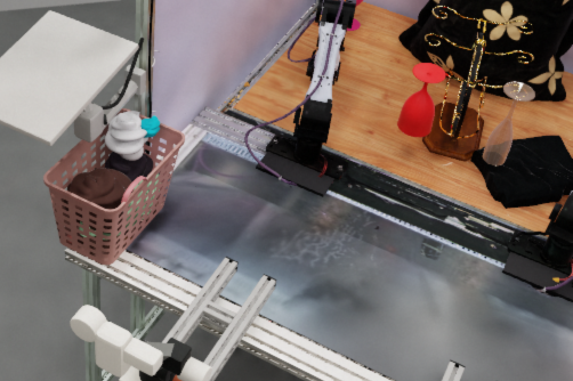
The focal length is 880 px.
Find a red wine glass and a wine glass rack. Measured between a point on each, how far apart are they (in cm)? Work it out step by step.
Red wine glass: at (413, 118), depth: about 208.0 cm
Wine glass rack: at (466, 129), depth: about 227.0 cm
Offset across the image: about 18.2 cm
Depth offset = 227.0 - 208.0 = 19.0 cm
Straight-line distance = sqrt(offset across the image^2 + depth offset^2) = sqrt(18.2^2 + 19.0^2) = 26.3 cm
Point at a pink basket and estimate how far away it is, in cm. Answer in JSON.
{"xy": [57, 192], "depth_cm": 177.4}
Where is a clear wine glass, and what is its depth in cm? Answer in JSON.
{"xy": [498, 148], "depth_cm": 208.2}
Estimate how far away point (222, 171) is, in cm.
211.2
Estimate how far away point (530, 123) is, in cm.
233.6
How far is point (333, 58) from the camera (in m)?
2.094
